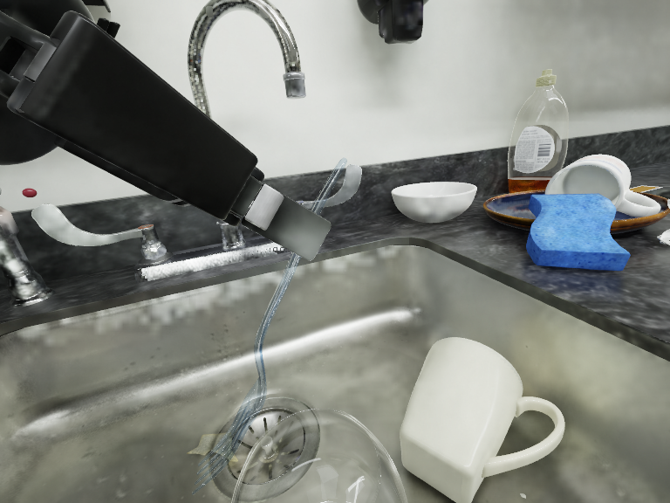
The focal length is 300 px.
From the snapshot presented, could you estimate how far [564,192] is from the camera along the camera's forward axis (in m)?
0.469

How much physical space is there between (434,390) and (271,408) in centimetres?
20.2

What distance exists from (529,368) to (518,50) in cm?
61.0

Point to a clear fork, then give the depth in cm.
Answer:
(250, 410), 14.6 cm

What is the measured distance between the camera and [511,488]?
0.815 feet

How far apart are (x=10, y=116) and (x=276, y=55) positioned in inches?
16.34

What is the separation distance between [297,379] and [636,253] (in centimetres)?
41.5

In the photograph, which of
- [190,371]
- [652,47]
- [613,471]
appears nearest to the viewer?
[613,471]

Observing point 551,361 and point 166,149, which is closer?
point 166,149

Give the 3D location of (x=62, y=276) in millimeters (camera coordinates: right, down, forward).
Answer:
(-384, 35, 418)

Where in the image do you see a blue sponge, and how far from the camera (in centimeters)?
(559, 226), 31.8 centimeters

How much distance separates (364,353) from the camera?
421 mm

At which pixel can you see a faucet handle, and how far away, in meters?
(345,190), 0.444 meters

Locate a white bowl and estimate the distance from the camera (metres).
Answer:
[423, 203], 0.454 metres

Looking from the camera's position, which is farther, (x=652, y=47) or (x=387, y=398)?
(x=652, y=47)

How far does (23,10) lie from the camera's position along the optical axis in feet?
0.310

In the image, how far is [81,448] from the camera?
0.324 m

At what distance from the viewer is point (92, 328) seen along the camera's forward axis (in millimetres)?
346

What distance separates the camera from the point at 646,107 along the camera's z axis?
765 mm

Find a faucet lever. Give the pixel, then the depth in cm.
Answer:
(52, 222), 33.6 cm

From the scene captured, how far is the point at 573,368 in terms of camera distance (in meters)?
0.258

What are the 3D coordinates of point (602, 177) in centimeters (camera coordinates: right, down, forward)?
(39.1, -10.8, 43.4)

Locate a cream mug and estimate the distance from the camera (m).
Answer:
[449,458], 0.220 m
